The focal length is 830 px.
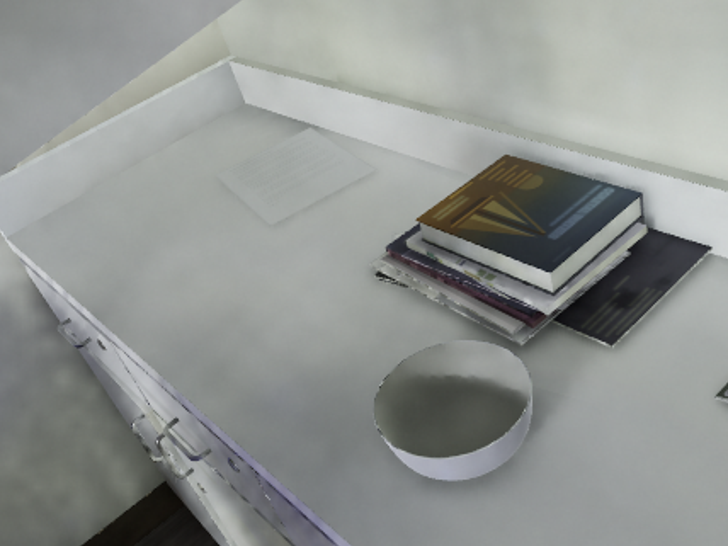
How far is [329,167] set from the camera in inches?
59.47

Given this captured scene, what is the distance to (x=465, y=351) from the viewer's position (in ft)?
3.073

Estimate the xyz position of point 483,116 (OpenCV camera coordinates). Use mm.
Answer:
(187, -243, 1270)

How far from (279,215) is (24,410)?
0.806m

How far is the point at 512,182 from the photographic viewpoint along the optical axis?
1146 mm

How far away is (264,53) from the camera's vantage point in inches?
67.82

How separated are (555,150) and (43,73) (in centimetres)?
74.6

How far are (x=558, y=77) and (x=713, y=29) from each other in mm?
253

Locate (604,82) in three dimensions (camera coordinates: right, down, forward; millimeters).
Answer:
(308, -243, 1036)

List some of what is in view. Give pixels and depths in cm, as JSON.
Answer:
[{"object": "white bowl", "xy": [427, 415], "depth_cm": 93.7}, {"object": "thick book", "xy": [538, 218], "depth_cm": 106.1}, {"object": "thin book", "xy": [489, 278], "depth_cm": 104.8}]

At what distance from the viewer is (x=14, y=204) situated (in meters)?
1.650

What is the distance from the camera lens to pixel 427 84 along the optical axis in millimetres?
1337

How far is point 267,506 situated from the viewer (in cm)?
109.8

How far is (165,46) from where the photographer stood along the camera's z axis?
687 mm

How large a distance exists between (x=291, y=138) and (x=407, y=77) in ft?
1.184
